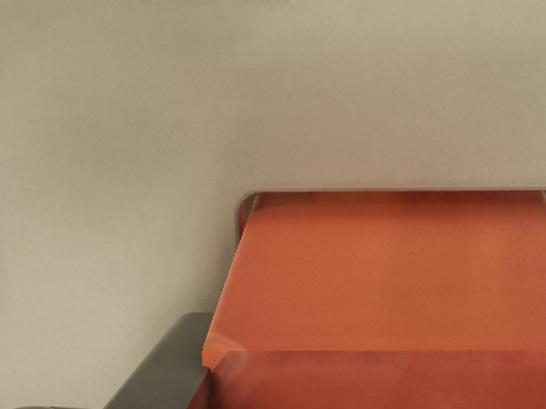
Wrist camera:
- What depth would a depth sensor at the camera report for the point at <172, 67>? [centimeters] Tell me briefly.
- Looks like 12.3 cm.
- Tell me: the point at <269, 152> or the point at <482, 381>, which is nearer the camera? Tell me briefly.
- Looks like the point at <482, 381>.
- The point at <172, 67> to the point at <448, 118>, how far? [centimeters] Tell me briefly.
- Roughly 2.5 cm.
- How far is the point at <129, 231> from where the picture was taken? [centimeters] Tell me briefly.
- 12.9 cm.
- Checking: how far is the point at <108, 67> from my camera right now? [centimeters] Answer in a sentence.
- It's roughly 12.4 cm from the lens.
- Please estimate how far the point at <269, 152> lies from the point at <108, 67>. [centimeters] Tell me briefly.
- roughly 1.6 cm
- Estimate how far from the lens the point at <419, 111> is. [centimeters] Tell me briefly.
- Roughly 12.2 cm from the viewpoint.
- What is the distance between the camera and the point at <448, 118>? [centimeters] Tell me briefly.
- Around 12.2 cm.
